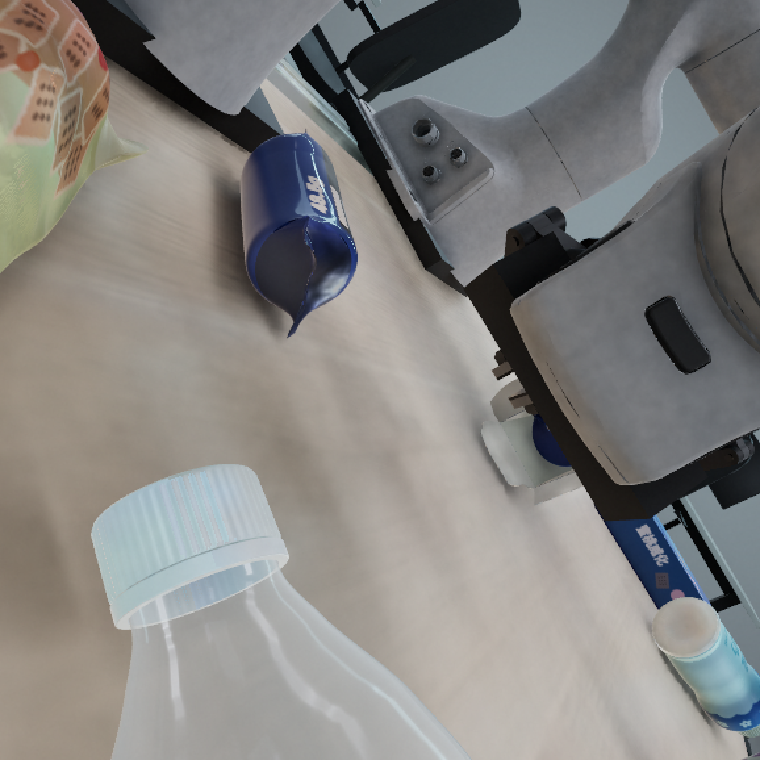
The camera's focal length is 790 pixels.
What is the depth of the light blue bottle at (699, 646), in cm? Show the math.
Actual span ≈ 14.8 cm
Edge pixels: (668, 602), (756, 727)
Span in the image = √((756 - 668)² + (727 - 602)²) = 153 px
Distance from the camera = focal length · actual span / span in the image = 790 · 14.8 / 153 = 76.4 cm
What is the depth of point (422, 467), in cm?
39.7
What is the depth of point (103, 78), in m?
0.20
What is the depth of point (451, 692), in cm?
28.2
